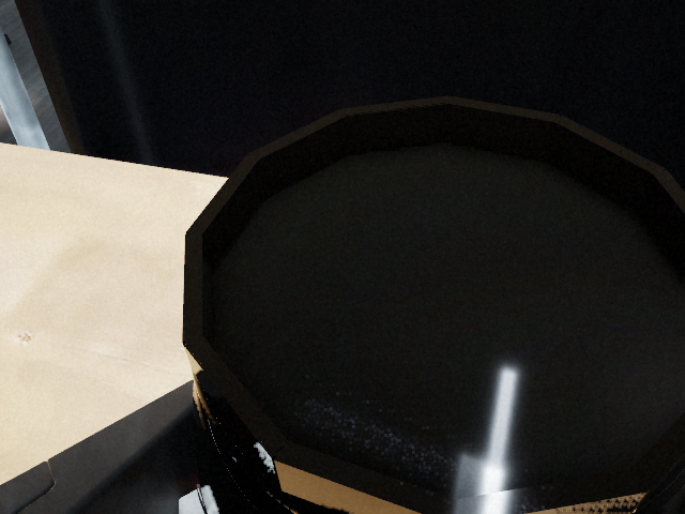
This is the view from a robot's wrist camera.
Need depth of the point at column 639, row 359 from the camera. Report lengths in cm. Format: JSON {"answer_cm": 6.6}
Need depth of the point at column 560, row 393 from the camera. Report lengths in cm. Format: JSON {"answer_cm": 6.4}
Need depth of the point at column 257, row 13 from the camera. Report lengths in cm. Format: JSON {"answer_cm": 61.2}
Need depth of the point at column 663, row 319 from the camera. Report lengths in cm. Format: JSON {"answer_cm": 7.0}
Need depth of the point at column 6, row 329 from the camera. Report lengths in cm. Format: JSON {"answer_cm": 32.5}
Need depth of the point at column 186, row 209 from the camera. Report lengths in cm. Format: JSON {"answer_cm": 38.8}
